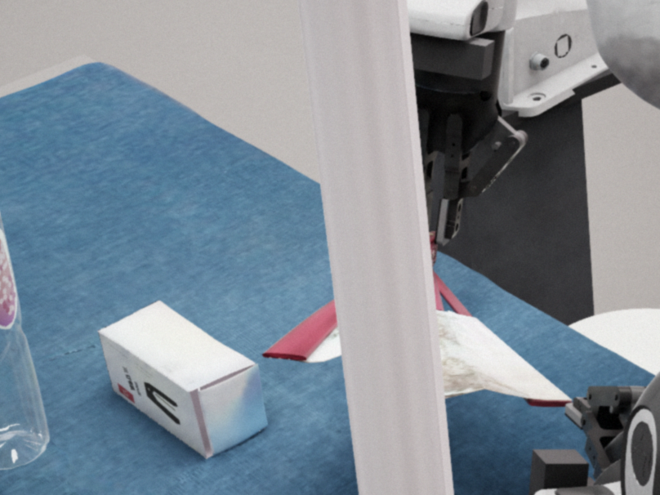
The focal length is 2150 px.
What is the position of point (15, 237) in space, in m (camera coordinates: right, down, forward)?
(-0.279, -0.009, 1.906)

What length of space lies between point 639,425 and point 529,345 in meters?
0.572

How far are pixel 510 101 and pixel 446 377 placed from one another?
607 millimetres

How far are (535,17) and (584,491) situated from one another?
34.02 inches

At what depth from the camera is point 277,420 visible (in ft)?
5.313

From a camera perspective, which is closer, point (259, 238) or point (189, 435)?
point (189, 435)

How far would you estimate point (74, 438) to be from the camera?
1629mm

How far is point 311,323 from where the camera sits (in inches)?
57.18

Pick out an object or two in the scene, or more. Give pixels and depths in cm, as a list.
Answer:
- clear plastic bottle (16, 425): 158.1 cm
- white cardboard box (208, 397): 156.3 cm

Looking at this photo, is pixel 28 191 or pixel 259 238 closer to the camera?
pixel 259 238

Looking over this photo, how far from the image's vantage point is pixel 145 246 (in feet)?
6.121

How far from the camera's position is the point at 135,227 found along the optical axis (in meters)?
1.896

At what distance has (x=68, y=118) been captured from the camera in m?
2.097

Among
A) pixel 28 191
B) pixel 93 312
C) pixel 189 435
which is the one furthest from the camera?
pixel 28 191

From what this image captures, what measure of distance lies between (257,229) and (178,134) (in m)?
0.212

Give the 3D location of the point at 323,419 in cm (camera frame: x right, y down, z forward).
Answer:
(-0.5, 12.9, 161.3)

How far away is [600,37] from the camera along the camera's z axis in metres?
1.114

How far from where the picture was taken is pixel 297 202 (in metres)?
1.902
